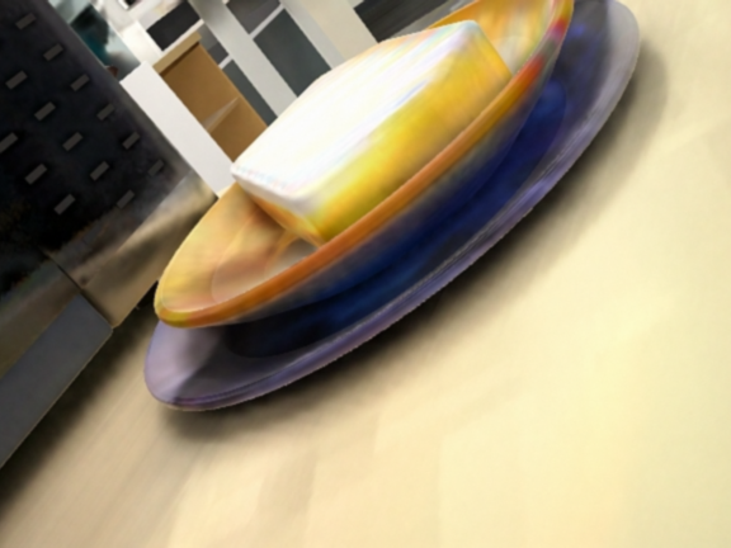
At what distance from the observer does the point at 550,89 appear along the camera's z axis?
0.360 metres

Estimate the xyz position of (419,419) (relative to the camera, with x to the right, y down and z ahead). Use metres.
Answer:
(0.015, 0.040, 0.239)

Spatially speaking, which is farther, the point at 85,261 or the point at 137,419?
the point at 85,261

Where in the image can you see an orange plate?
(235, 270)

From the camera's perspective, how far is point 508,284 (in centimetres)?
26.7

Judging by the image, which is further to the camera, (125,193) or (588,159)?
(125,193)

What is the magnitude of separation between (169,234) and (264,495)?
26.3cm

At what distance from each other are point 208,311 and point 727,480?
192mm

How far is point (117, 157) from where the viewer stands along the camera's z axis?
1.580ft

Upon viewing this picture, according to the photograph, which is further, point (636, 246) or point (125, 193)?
point (125, 193)

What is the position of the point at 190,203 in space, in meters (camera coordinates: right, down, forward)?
(-0.105, -0.042, 0.512)

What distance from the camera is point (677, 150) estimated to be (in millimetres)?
265

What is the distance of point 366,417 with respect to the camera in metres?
0.258

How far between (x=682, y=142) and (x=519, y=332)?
8.2 centimetres

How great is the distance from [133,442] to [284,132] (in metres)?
0.161

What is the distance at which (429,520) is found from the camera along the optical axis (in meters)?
0.203

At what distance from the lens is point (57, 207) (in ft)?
1.459

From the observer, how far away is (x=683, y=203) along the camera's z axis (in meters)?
0.240
